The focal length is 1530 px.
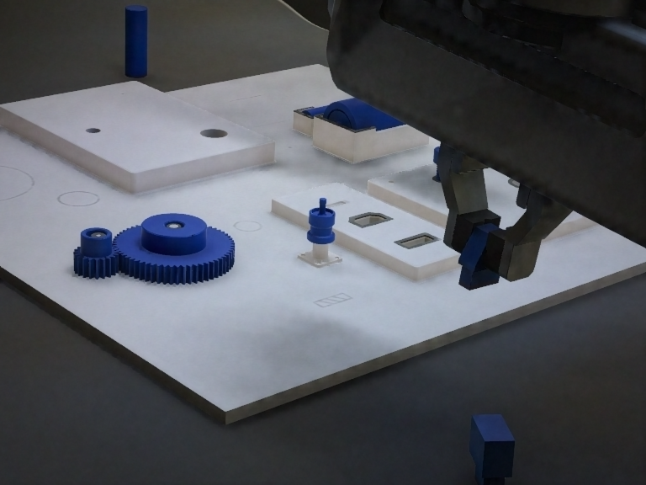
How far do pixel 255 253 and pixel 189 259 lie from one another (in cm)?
4.8

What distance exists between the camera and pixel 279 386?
0.664 m

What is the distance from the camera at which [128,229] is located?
0.796 m

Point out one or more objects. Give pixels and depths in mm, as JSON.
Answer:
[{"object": "blue stepped cylinder", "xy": [325, 217], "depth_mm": 781}, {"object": "blue block", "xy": [477, 274], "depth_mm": 644}, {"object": "large blue gear", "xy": [196, 243], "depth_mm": 770}]

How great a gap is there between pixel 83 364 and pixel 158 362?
0.118 feet

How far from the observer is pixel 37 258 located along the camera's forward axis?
30.66 inches

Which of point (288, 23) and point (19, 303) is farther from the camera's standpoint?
point (288, 23)

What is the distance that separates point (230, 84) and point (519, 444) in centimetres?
50.2

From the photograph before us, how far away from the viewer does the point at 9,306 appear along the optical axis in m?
0.740

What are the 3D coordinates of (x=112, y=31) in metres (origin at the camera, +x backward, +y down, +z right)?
(-1.221, -0.169, -0.169)

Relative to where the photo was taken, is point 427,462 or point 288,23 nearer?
point 427,462

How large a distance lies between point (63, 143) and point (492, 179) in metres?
0.256

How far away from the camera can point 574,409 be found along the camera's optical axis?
2.207 ft

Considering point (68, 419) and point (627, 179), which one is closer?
point (627, 179)

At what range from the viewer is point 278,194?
88.1cm

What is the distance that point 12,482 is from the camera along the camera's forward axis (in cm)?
59.0

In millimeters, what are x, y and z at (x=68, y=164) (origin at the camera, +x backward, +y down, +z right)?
(-910, -46, -152)

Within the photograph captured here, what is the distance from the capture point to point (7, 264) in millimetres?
769
